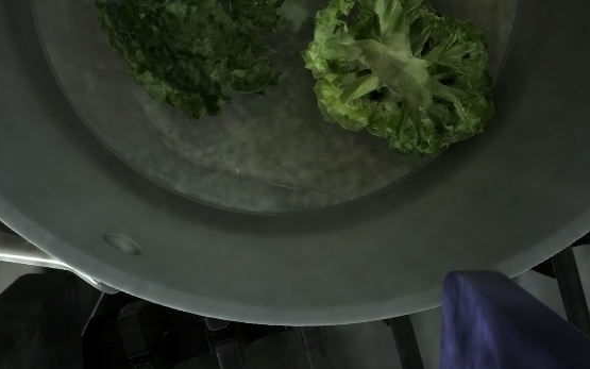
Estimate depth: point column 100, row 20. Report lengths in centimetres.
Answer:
Point column 100, row 20 sits about 19 centimetres away.
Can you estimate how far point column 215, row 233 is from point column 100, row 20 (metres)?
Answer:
The distance is about 0.08 metres.
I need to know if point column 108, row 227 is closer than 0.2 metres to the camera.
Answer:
yes
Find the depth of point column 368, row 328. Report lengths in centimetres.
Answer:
Roughly 31 centimetres.
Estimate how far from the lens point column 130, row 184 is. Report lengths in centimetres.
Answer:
Depth: 20 centimetres.
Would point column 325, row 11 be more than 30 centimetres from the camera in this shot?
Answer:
no
